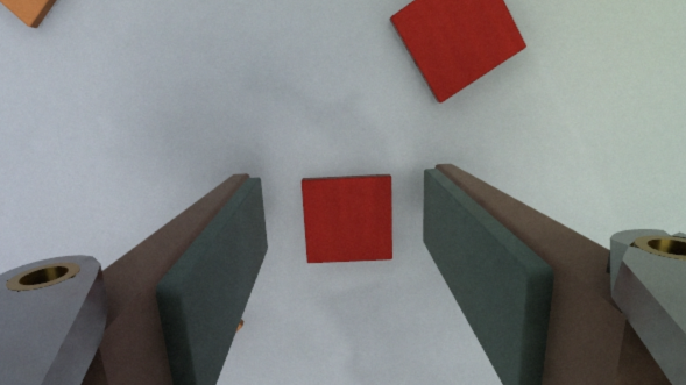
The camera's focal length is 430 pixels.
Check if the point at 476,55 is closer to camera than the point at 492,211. No
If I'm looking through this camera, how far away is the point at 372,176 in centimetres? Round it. 12 cm
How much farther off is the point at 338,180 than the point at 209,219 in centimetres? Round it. 5 cm
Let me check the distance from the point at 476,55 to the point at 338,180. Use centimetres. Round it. 5 cm
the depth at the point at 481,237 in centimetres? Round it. 7 cm
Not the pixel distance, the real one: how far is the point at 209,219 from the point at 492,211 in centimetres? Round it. 5 cm
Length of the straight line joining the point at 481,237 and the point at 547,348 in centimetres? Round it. 2 cm
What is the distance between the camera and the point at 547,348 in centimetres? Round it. 5 cm
